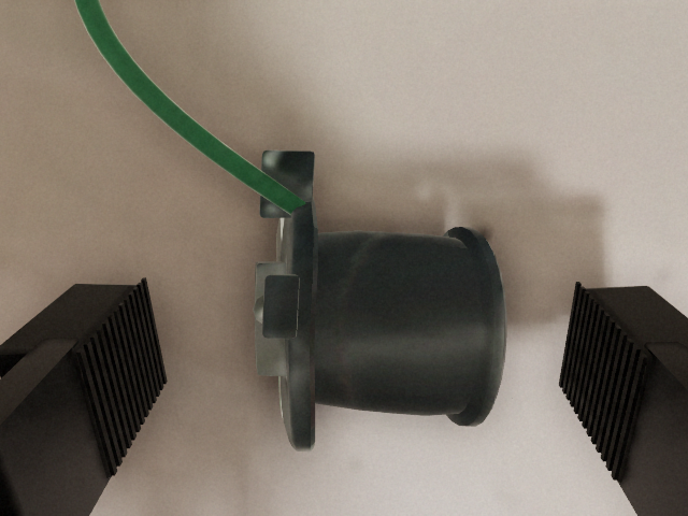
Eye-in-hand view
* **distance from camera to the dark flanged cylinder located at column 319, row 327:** 2.5 inches
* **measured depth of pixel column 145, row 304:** 2.7 inches
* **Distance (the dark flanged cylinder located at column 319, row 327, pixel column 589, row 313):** 1.3 inches
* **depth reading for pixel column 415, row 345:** 2.6 inches
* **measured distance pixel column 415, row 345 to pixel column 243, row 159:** 1.3 inches
